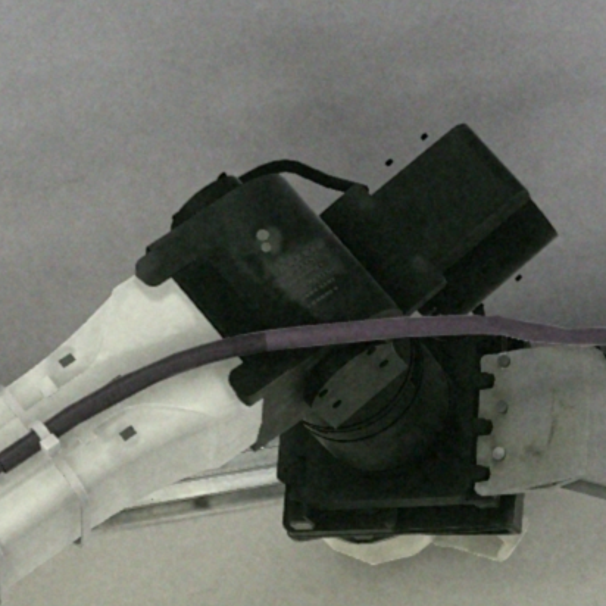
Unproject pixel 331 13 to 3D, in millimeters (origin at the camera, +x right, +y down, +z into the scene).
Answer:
(11, -111, 950)

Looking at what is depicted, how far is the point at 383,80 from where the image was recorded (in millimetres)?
1006

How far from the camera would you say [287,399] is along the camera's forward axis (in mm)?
848

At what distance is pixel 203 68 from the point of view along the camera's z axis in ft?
3.191

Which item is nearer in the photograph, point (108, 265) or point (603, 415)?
point (603, 415)

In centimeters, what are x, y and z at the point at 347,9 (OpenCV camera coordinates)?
(1.7, -11.3, 94.9)

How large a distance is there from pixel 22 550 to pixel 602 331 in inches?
8.67

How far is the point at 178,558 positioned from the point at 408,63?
336mm

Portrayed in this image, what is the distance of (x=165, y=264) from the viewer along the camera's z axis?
837mm

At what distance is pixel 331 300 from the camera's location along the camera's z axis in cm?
83.7

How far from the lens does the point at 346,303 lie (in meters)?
0.838

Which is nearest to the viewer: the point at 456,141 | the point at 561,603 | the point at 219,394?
the point at 219,394

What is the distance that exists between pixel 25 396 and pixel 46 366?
1.3 cm

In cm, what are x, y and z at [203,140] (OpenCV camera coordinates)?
(-4.1, -6.8, 102.8)

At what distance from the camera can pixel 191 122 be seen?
39.85 inches

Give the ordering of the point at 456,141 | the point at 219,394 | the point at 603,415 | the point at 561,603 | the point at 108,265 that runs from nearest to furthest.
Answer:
1. the point at 219,394
2. the point at 456,141
3. the point at 603,415
4. the point at 108,265
5. the point at 561,603

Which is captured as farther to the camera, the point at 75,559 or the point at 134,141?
the point at 75,559

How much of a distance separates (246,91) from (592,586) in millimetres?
357

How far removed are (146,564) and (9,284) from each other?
0.179 meters

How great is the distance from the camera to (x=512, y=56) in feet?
3.301

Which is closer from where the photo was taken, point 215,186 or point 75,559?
point 215,186

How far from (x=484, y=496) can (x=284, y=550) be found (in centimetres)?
25.8

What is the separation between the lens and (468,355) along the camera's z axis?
1.006 m
